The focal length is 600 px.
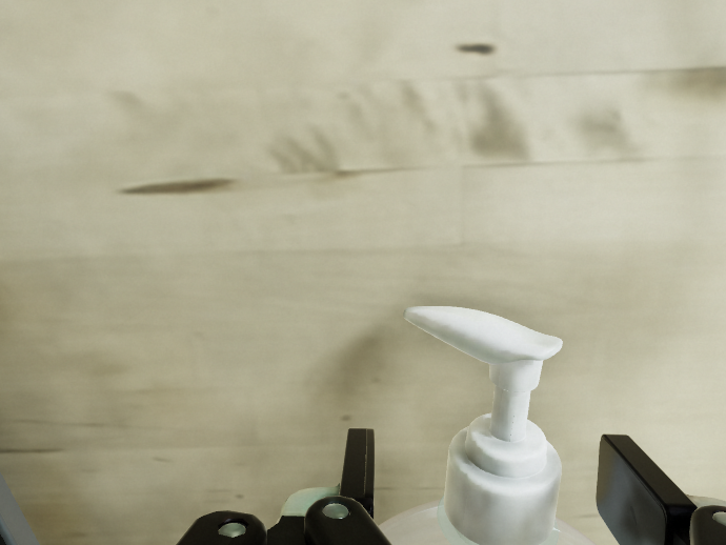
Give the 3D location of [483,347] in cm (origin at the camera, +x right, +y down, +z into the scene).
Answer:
(3.0, 1.9, 15.0)

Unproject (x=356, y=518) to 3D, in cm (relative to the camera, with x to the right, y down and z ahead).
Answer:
(-0.1, 4.5, 11.0)

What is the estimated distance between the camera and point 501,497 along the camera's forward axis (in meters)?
0.151

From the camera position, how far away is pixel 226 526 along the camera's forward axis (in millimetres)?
108

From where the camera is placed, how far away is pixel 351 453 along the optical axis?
5.55 inches

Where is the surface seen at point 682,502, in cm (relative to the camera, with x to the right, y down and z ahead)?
(6.5, 4.7, 12.2)

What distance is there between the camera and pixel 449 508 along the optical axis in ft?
0.540

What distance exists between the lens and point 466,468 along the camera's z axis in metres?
0.157

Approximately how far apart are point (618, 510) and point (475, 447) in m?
0.036

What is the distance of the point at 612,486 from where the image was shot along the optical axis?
0.482 ft

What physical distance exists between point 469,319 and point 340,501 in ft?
0.200

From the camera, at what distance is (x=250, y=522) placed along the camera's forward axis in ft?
0.357

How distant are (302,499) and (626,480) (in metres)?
0.075

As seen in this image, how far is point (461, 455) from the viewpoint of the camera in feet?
0.530

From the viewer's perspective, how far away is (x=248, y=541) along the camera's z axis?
0.340ft
